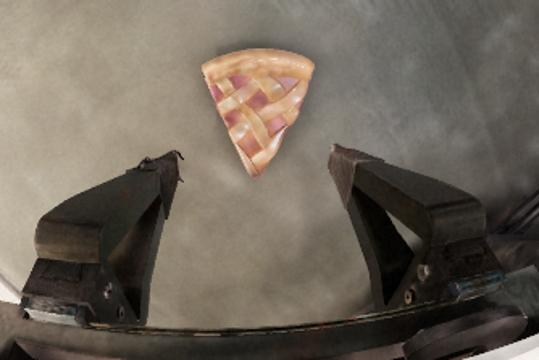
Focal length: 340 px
I need the approach-axis distance from the fingertips to the brown triangular wedge near (250, 99). Measure in inches. Just the number.
1.2
Homework: in the wrist camera image, how far above or below the gripper axis is the brown triangular wedge near (250, 99)? Measure in inches.
0.5 up
In camera terms, does the TCP go up or down to point at the spot at (244, 5)?
up
Range to the spot at (244, 5)? Measure in inches. Just the number.
6.7
On which side, left or right, of the fingers is the spot at (315, 102)?
right
From the gripper's perspective, how far above or below its aim is the spot at (315, 102)? Measure in inches.
0.2 up
